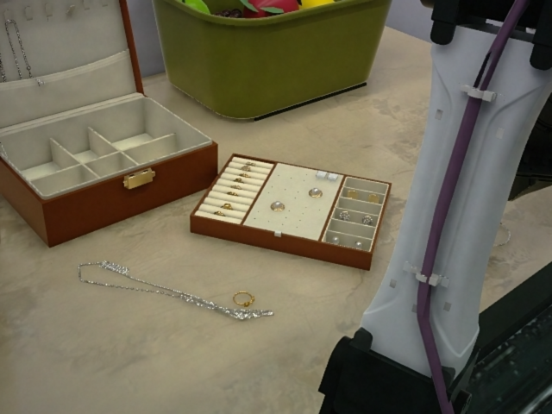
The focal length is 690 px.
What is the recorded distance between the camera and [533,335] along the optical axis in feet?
2.27

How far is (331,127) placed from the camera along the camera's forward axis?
1036 millimetres

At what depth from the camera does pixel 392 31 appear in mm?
1399

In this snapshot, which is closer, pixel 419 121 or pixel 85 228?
pixel 85 228

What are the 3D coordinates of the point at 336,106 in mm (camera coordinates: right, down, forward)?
(96, -158, 1096)

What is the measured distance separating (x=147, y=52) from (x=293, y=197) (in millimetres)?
476

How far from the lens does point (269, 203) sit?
2.659ft

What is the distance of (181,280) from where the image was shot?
2.384ft

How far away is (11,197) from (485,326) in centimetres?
54.5

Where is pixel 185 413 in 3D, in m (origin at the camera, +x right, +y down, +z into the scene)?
(-0.076, 0.174, 0.585)

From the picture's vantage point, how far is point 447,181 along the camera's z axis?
1.184ft

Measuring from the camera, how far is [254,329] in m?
0.67

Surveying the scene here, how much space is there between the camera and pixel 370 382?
1.376ft

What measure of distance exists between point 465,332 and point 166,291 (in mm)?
381

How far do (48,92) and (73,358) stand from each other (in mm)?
393

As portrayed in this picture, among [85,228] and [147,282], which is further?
[85,228]

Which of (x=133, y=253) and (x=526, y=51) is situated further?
(x=133, y=253)
